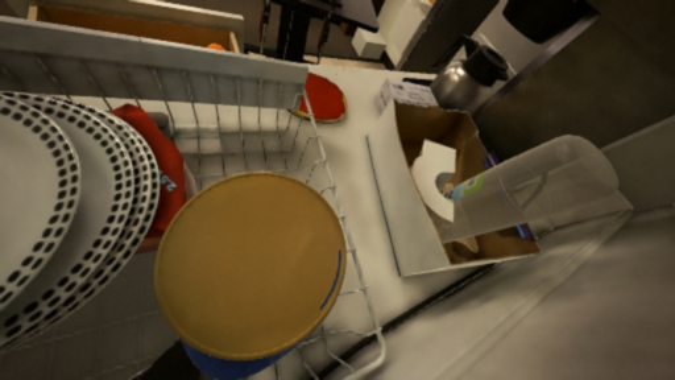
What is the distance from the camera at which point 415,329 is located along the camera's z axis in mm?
315

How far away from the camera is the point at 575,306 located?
0.800ft

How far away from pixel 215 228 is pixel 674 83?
0.589 m

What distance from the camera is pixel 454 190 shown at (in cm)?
37.7

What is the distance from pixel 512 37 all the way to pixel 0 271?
1.047 m

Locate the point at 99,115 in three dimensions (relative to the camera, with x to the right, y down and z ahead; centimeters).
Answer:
(-27.4, -8.6, 25.3)

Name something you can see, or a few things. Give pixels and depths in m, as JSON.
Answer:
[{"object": "dinner plate", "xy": [141, 189], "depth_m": 0.234}, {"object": "clear bottle", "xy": [575, 160], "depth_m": 0.232}, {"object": "white dish rack", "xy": [116, 57], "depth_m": 0.273}]

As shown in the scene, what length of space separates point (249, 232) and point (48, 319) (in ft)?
0.568

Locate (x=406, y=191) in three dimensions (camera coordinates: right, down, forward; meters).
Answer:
(0.114, 0.003, 0.363)

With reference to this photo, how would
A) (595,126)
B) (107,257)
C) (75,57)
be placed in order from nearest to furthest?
(107,257) < (75,57) < (595,126)

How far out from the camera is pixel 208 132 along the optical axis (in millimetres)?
393

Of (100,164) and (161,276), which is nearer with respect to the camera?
(161,276)

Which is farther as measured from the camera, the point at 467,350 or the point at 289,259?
the point at 467,350

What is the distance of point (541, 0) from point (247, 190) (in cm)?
62.5

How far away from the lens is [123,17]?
1.732 feet

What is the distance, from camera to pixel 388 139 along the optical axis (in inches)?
16.40

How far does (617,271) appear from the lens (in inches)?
11.16

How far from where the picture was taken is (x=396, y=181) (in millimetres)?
390
